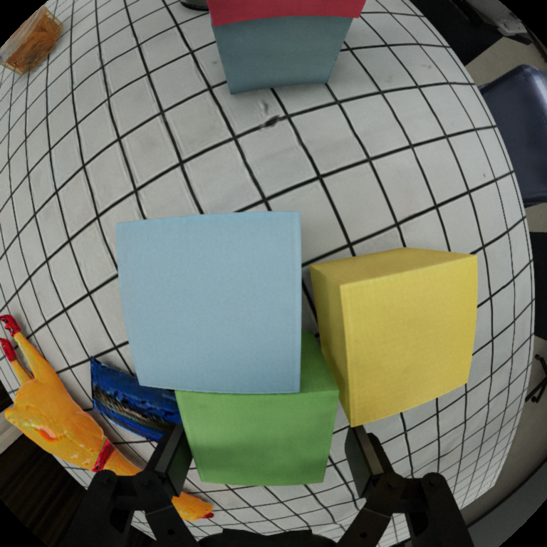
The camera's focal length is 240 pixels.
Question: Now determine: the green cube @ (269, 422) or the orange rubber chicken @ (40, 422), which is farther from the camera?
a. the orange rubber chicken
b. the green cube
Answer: a. the orange rubber chicken

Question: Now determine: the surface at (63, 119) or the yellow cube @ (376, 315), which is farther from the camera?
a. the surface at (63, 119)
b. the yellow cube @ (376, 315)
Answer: a. the surface at (63, 119)

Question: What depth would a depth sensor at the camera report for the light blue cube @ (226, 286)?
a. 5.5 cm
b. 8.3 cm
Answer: b. 8.3 cm

